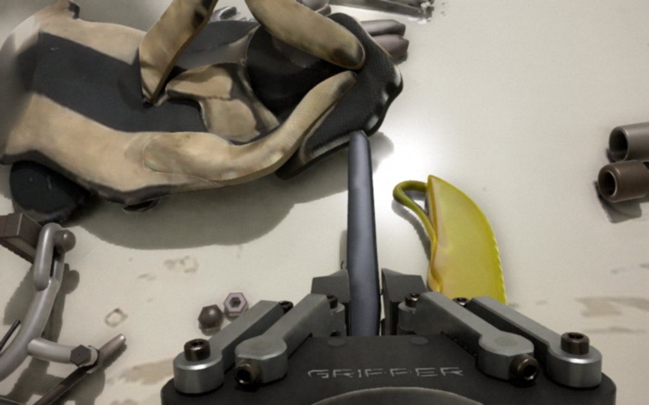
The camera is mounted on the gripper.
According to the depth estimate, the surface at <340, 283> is 19 centimeters from the camera.
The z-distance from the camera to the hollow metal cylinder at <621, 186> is 27 centimeters.
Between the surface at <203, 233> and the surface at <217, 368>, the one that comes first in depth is the surface at <217, 368>.
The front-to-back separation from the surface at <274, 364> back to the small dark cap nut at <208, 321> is 14 centimeters.
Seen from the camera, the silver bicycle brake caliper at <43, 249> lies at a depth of 26 centimeters.
